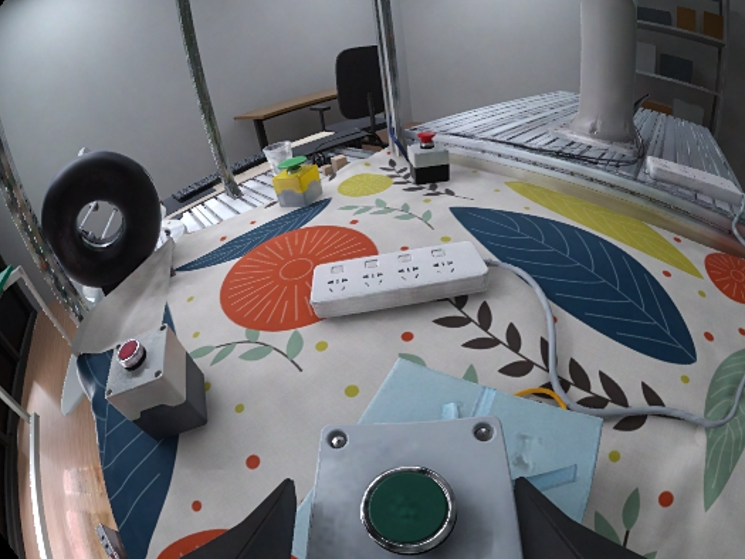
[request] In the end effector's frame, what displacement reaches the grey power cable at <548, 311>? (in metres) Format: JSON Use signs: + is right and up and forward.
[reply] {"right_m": 0.153, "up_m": 0.045, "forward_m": 0.220}
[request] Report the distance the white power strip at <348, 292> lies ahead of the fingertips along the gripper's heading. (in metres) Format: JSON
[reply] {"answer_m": 0.265}
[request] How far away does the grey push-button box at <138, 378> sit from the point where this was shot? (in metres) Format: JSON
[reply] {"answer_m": 0.212}
